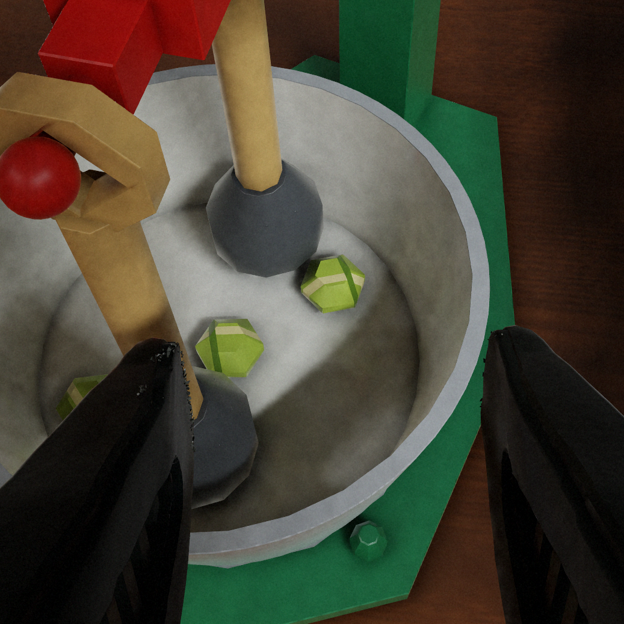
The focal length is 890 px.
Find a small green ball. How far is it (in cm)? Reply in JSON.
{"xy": [333, 289], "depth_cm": 25.7}
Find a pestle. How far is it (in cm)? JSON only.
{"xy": [277, 201], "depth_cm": 24.4}
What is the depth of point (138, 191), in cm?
12.8
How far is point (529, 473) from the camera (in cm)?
7.7
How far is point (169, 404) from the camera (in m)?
0.09
